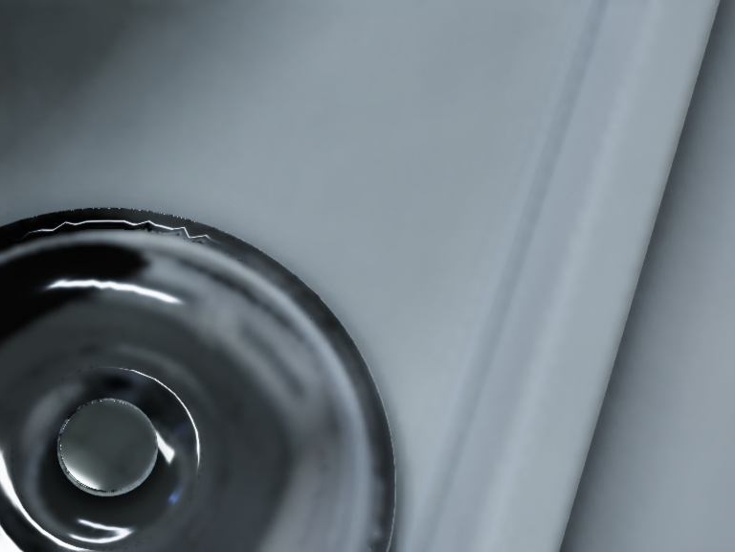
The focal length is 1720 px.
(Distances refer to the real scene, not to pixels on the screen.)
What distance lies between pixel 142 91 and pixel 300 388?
0.213ft

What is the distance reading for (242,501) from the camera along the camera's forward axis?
0.266m

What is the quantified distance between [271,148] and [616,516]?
0.287 feet

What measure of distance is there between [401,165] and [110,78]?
54 millimetres

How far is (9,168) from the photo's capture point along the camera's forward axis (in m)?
0.296

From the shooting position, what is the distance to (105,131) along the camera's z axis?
0.301 metres

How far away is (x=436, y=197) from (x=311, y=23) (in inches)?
1.61

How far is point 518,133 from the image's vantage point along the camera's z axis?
1.024 ft

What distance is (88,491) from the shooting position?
257 mm

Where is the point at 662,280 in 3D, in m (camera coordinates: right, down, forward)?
(0.053, 0.001, 0.312)

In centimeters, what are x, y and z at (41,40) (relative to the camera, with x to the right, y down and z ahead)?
(-5.8, -4.2, 30.6)

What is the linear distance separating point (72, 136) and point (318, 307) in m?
0.054

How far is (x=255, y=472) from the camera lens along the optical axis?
268mm

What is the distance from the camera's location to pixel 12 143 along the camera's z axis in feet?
0.976

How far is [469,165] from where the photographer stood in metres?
0.308

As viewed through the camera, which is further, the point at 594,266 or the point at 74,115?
the point at 74,115

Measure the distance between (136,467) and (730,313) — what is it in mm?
115

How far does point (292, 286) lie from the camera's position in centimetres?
29.0

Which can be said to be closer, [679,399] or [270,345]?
[270,345]

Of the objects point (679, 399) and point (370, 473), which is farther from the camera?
point (679, 399)

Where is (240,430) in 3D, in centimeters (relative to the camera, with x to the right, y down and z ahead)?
(-2.0, 2.4, 27.0)
